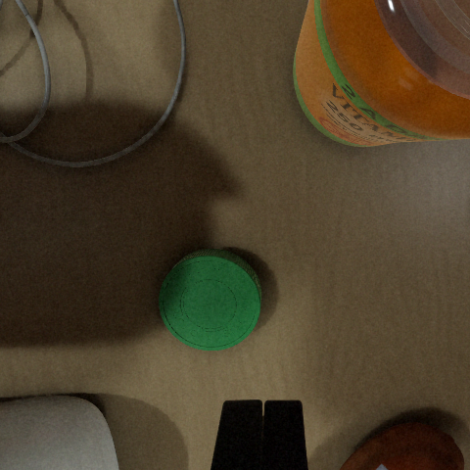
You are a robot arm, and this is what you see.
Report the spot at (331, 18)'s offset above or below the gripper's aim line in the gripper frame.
Estimate: 92 millimeters up.
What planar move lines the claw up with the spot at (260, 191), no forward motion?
Move 6 millimeters to the left and 30 millimeters up to align with the spot at (260, 191).
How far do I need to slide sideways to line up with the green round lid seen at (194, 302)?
My estimate is 51 millimeters to the left.
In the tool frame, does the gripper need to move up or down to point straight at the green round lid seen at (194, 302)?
To aim directly at the green round lid seen at (194, 302), the end effector must shift, in its own frame, down.
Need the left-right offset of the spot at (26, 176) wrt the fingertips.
Best guess: 165 millimeters to the left.
